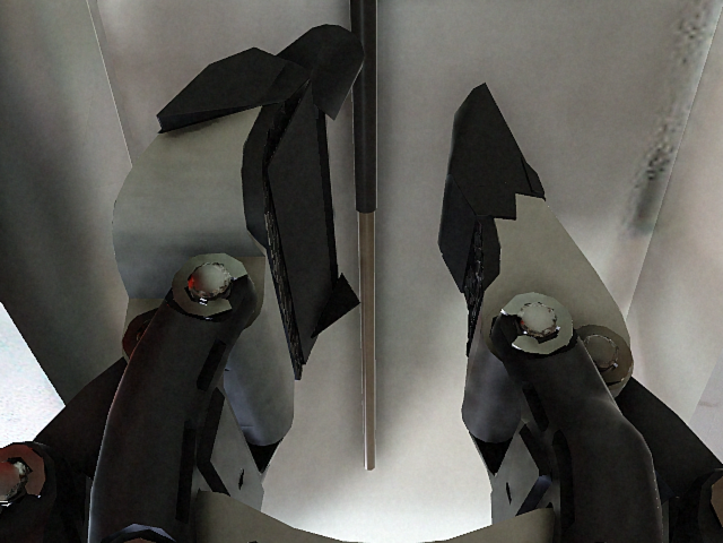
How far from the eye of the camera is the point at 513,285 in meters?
0.098

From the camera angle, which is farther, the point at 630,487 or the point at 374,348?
the point at 374,348

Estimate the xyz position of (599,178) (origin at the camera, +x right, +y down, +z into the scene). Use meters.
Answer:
(0.057, -0.023, 0.165)

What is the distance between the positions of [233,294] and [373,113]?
3.18 inches

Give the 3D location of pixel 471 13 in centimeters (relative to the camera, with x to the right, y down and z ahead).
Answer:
(2.3, -5.3, 14.0)

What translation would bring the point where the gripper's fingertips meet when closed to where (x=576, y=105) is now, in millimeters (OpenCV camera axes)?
(41, -9, 25)

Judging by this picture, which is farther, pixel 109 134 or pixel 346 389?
pixel 346 389

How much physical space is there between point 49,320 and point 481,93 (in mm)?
86

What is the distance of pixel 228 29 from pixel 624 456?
116mm

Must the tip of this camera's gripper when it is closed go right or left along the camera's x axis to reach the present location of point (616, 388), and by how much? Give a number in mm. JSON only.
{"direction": "right", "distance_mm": 25}

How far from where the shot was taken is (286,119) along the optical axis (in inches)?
3.60

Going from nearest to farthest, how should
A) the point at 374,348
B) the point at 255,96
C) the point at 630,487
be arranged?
the point at 630,487 → the point at 255,96 → the point at 374,348

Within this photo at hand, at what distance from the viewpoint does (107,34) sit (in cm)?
14.5

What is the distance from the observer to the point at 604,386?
3.15 inches

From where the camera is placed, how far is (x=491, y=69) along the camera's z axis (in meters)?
0.148

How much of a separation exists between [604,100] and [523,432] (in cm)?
9.7

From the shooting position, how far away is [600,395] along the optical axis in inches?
3.04

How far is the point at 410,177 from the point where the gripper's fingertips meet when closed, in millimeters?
38

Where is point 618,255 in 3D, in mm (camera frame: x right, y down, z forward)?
(68, -4, 180)

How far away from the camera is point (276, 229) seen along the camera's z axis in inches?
3.80

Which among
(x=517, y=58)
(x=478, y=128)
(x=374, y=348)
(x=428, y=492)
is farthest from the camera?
(x=428, y=492)

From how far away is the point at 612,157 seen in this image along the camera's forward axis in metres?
0.161

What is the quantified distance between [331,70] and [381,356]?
12.5cm

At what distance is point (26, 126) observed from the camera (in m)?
0.115

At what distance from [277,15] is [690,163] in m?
0.098

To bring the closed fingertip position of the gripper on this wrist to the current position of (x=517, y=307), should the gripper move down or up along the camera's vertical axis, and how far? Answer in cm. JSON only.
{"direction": "down", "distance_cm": 3.3}

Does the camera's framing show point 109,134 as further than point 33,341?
Yes
